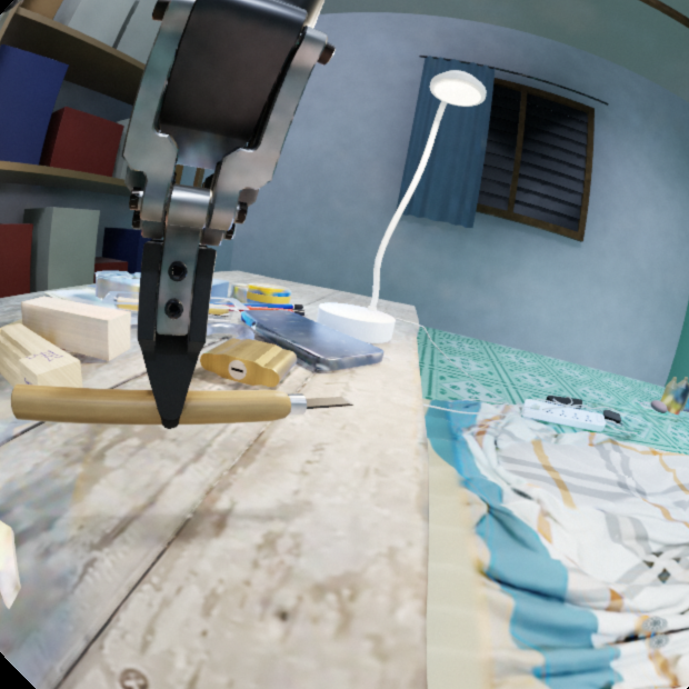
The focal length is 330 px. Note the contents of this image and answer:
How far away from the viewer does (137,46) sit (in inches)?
27.58

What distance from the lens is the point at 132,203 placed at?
0.060 meters

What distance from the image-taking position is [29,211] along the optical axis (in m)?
0.756

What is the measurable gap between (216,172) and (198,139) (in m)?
0.012

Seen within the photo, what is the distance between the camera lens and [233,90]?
5.5 cm

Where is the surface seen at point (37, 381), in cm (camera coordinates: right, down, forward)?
(-15.6, 2.0, 11.7)

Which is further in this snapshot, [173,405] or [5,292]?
[5,292]

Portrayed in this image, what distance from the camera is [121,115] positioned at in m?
1.086

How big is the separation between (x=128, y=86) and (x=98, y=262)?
76.7cm

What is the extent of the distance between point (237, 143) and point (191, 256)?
3.2cm

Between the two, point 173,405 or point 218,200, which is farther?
point 173,405

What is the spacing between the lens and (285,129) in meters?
0.064

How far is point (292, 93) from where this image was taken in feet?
0.195

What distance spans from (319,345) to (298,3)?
0.269 m

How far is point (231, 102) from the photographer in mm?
58

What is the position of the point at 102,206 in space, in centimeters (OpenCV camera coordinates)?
(-118.8, -65.5, 122.0)

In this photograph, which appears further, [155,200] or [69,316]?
[69,316]

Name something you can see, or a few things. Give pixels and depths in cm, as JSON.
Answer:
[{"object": "plain pale wood block", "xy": [55, 326], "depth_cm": 19.3}, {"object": "dark smartphone", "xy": [320, 346], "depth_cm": 30.7}, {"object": "wooden handled chisel", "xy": [73, 410], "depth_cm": 8.2}, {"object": "brass padlock", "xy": [241, 365], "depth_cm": 21.9}, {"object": "white power strip", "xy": [570, 413], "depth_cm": 95.2}]
